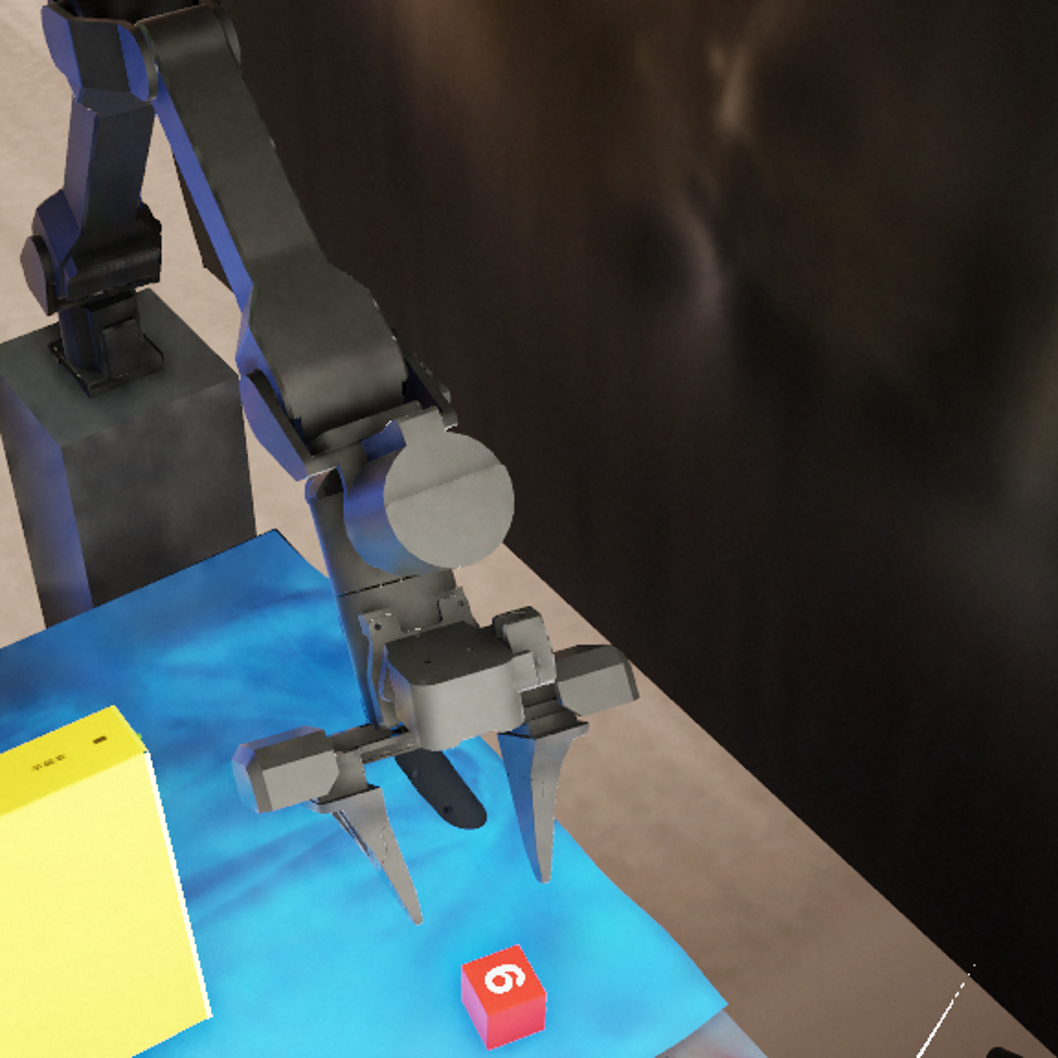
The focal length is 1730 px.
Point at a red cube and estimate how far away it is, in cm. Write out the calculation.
Location: (500, 1003)
Edge pixels: (488, 955), (519, 1038)
Size in pixels = √((519 - 488)² + (1038 - 955)²) = 89 px
Real size ≈ 4.1 cm
Depth = focal length · real size / size in pixels = 1730 · 4.1 / 89 = 79.7 cm
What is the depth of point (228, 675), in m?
1.004
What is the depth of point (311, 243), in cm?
81.6
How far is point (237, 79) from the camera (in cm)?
83.4
